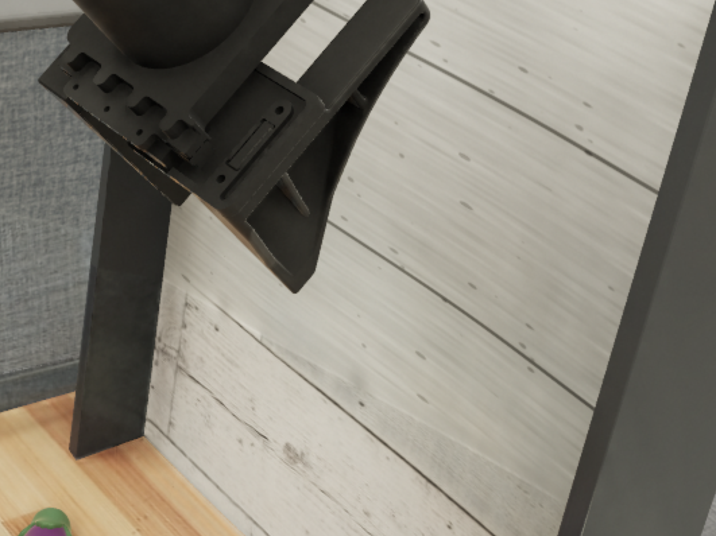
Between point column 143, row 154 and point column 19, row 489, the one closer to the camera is point column 143, row 154.
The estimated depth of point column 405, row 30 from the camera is 18.9 in.
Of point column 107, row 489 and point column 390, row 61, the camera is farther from point column 107, row 489.
